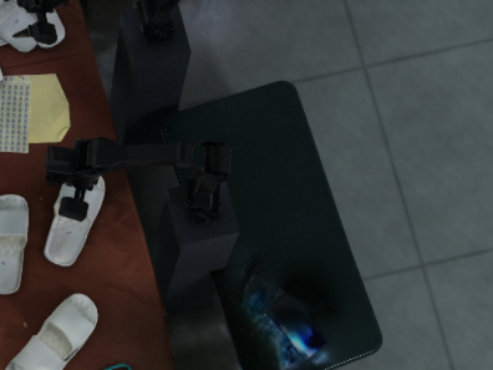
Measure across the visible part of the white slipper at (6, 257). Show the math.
Real span: about 23.6 cm
Opposite edges: (6, 194), (6, 293)
Span in the image = 293 - 194 = 99 px
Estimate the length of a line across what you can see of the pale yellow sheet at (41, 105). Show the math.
Real span: about 18.0 cm
Opposite edges: (28, 74), (56, 141)
Span in the image = sqrt((56 - 28)^2 + (141 - 74)^2) = 73 px
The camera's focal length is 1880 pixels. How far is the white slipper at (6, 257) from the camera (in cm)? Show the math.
Distance from the camera = focal length * real span / span in the image = 1880 * 23.6 / 99 = 448.2 cm
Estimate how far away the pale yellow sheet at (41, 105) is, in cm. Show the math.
Distance from the camera = focal length * real span / span in the image = 1880 * 18.0 / 73 = 463.6 cm
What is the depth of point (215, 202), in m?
4.333
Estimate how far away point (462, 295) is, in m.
5.209
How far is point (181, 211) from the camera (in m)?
4.424
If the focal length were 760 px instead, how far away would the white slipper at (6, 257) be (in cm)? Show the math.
Distance from the camera = focal length * real span / span in the image = 760 * 23.6 / 99 = 181.2 cm
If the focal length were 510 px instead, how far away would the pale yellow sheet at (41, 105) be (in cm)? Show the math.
Distance from the camera = focal length * real span / span in the image = 510 * 18.0 / 73 = 125.8 cm
